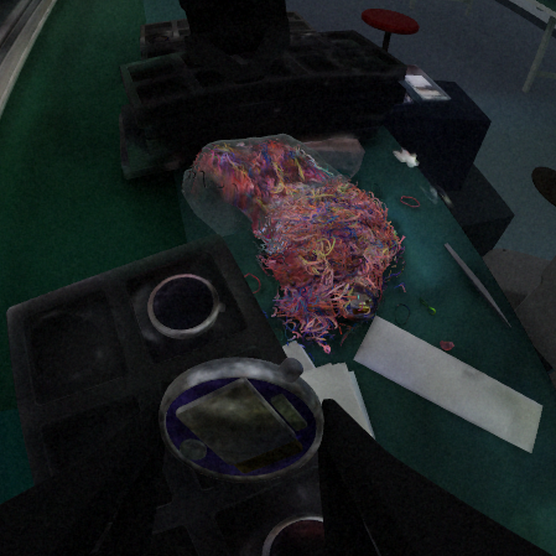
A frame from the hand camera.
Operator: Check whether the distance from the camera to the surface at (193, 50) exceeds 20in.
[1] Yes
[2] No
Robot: 2
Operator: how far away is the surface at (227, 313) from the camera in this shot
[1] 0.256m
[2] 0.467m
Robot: 1
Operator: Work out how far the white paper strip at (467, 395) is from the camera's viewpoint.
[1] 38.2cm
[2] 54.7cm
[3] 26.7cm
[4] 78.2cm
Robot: 1
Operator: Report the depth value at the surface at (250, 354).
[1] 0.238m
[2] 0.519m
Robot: 1
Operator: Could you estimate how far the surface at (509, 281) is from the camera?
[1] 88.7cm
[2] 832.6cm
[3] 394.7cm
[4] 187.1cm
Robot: 1
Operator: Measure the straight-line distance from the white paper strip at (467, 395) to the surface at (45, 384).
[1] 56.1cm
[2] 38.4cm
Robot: 2
